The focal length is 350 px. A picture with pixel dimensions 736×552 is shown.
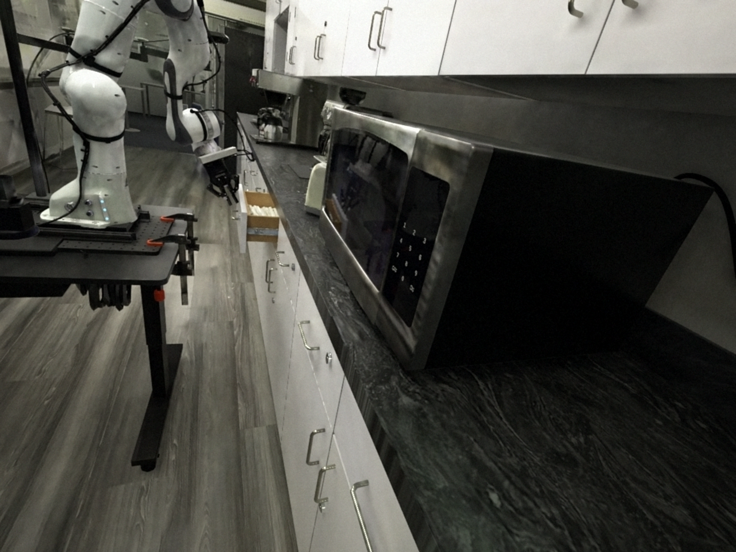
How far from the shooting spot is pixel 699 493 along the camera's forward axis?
451 mm

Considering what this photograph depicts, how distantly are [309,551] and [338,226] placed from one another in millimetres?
788

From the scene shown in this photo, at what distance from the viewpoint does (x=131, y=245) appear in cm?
99.1

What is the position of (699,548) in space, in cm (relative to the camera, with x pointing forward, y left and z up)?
(38.5, -36.1, -29.6)

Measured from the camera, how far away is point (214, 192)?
1347 mm

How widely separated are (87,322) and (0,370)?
38.0 cm

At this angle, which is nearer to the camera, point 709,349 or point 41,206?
point 709,349

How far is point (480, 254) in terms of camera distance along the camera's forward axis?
1.476 feet

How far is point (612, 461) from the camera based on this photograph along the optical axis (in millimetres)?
472

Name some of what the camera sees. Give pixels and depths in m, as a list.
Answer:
- coffee maker [313,97]: 2.386 m
- cabinet door [284,306]: 1.191 m
- robot desk [58,264]: 0.859 m

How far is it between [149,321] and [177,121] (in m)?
0.673

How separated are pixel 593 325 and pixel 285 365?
0.890 m

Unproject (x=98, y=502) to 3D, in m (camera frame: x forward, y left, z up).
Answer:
(1.083, 0.825, -0.693)

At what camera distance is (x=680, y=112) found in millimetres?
665

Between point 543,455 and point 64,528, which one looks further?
point 64,528

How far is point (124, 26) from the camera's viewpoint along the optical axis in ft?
2.725

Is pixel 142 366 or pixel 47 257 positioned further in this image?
pixel 142 366

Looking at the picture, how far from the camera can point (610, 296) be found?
1.920ft
